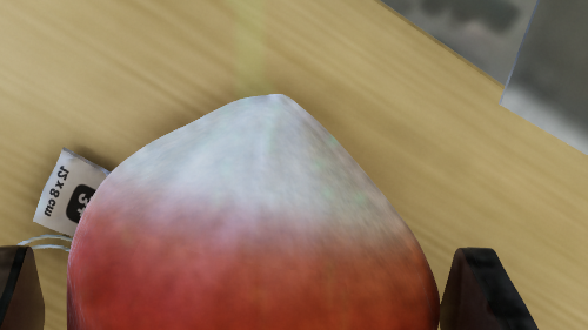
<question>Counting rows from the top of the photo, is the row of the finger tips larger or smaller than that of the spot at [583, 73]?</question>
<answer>Larger.</answer>
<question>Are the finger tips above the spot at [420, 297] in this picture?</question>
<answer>Yes.</answer>
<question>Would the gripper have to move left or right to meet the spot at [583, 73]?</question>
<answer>Right.</answer>
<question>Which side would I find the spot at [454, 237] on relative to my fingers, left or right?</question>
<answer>Right.</answer>
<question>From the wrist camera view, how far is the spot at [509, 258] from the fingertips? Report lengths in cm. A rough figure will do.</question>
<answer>8cm.</answer>
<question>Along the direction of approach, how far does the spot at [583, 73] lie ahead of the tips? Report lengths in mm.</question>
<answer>7mm.</answer>
